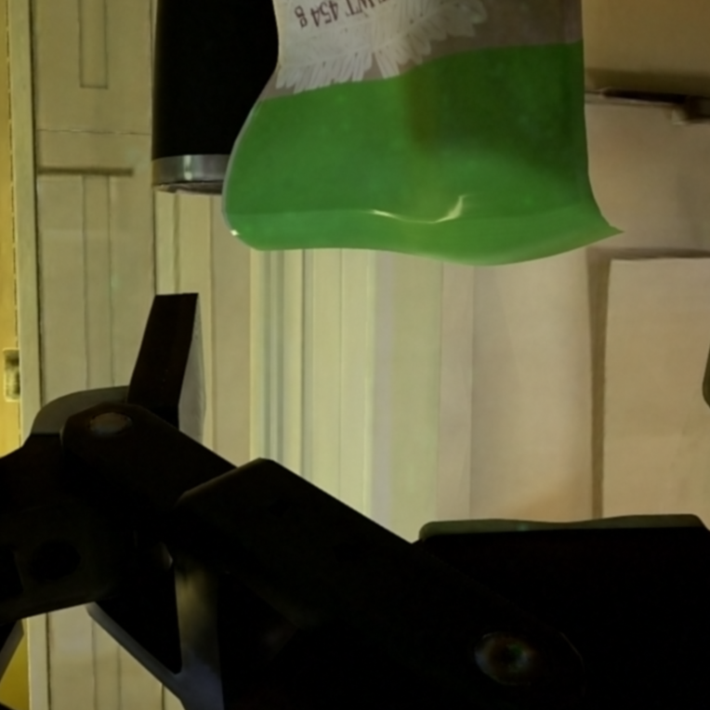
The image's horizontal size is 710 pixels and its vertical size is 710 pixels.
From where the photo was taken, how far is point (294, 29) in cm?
23.7

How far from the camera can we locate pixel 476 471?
6.042 ft

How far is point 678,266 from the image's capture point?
1937 millimetres

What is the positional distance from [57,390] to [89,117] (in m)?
0.443

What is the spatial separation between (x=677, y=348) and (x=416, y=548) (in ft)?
6.446

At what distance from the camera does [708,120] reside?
6.211 feet

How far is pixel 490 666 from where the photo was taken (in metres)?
0.076

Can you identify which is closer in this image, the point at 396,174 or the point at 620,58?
the point at 396,174

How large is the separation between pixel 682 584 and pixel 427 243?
13.0 centimetres

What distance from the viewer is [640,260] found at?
1907mm

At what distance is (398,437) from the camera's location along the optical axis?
606 mm

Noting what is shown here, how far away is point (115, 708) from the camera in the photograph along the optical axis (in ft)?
5.429

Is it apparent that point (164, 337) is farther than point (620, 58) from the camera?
No

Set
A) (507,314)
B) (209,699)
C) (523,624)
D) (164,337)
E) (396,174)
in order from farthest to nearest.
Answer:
(507,314) → (396,174) → (164,337) → (209,699) → (523,624)

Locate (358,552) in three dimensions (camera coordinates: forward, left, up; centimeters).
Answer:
(8.8, 0.0, -1.8)

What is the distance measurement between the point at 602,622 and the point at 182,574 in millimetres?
42

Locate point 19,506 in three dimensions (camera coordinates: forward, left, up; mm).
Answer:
(109, 38, -17)
